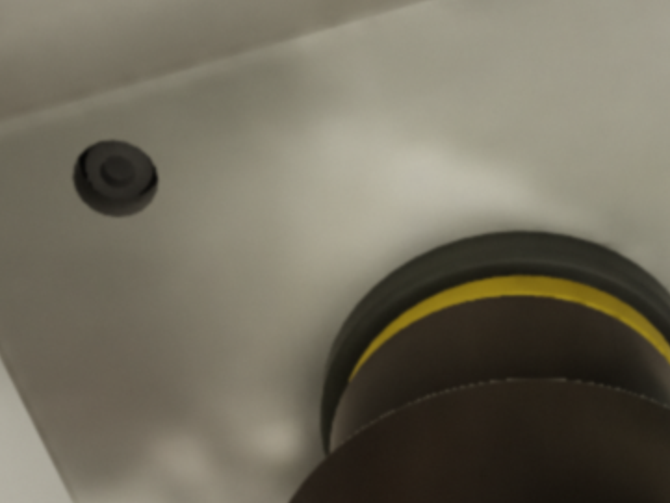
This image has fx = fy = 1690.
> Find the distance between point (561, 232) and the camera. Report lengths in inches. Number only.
5
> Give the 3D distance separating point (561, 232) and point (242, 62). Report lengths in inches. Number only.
1
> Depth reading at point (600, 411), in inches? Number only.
4
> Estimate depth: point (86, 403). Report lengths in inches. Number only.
6
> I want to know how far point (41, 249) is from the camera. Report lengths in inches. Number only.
5
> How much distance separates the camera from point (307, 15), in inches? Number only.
5
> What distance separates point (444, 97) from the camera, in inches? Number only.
5
